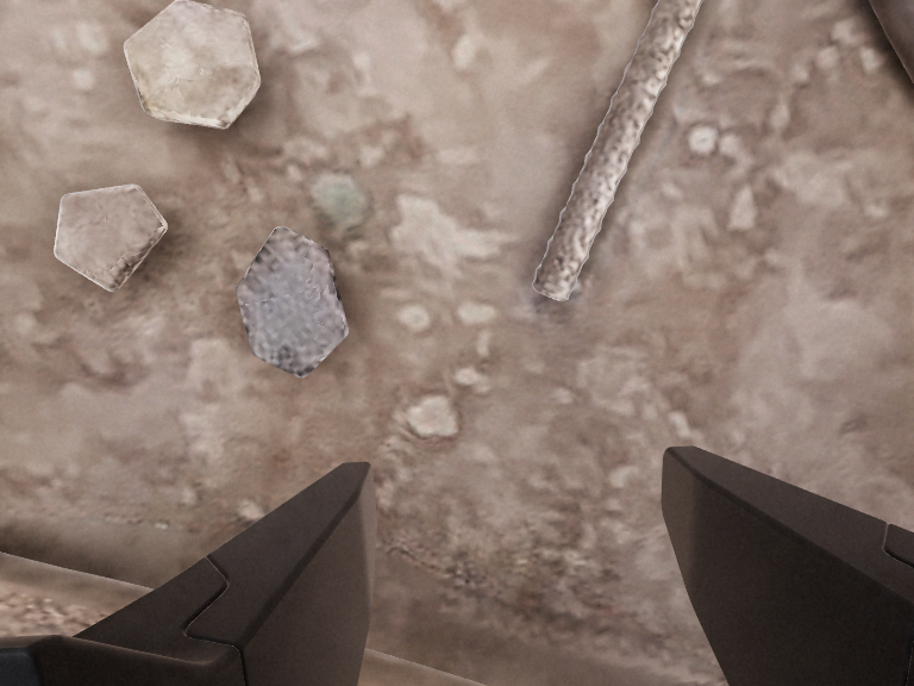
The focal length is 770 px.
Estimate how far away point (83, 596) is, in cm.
15.7
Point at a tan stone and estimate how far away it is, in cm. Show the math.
Location: (176, 74)
Edge pixels: (125, 53), (259, 72)
Size in pixels = sqrt((259 - 125)^2 + (72 - 53)^2) = 135 px
Physical size ≈ 2.9 cm
Depth = focal length * physical size / size in pixels = 770 * 2.9 / 135 = 16.5 cm
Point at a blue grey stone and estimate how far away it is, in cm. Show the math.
Location: (277, 292)
Edge pixels: (272, 231), (308, 374)
Size in pixels = sqrt((308 - 272)^2 + (374 - 231)^2) = 147 px
Physical size ≈ 3.3 cm
Depth = focal length * physical size / size in pixels = 770 * 3.3 / 147 = 17.3 cm
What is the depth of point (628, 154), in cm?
16.5
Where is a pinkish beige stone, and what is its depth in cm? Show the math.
Location: (102, 229)
Edge pixels: (71, 267), (138, 185)
Size in pixels = sqrt((138 - 71)^2 + (267 - 185)^2) = 106 px
Physical size ≈ 2.3 cm
Depth = focal length * physical size / size in pixels = 770 * 2.3 / 106 = 16.7 cm
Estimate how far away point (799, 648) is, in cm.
7.4
